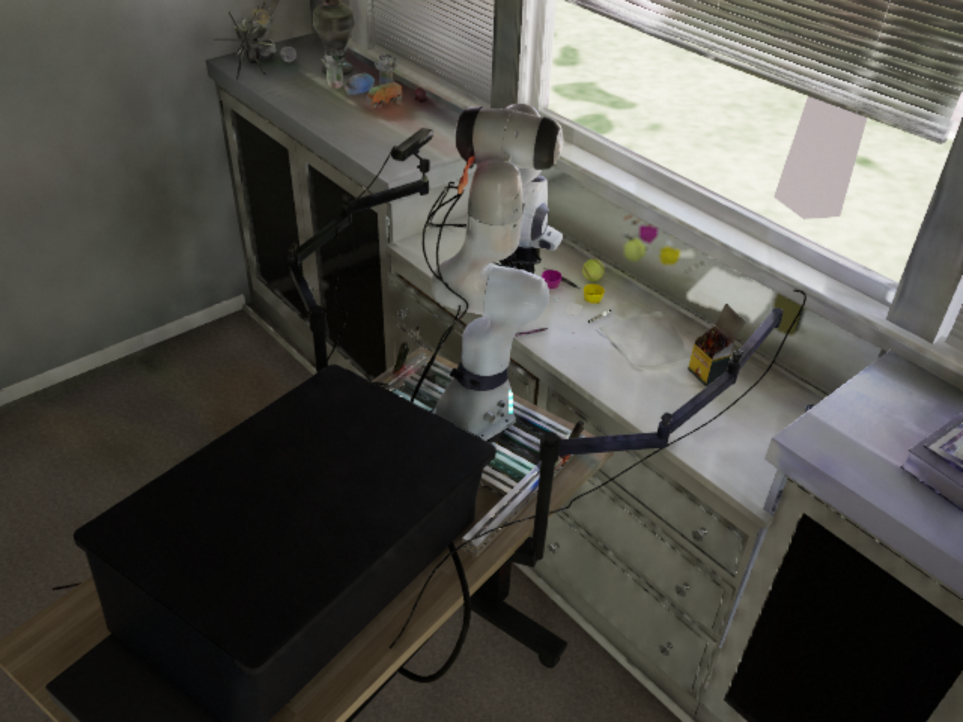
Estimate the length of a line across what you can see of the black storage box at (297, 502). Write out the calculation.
True size ≈ 69.8 cm
Opposite edges: (140, 657), (404, 398)
Apparent size = √((404 - 140)² + (657 - 398)²) = 370 px
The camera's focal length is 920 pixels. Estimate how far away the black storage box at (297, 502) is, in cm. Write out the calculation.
Distance = focal length · true size / apparent size = 920 · 69.8 / 370 = 173.6 cm
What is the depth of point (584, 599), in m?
2.696
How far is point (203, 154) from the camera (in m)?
3.438
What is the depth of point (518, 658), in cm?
265.1
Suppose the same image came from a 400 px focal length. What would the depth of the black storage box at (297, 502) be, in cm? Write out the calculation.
Distance = focal length · true size / apparent size = 400 · 69.8 / 370 = 75.5 cm
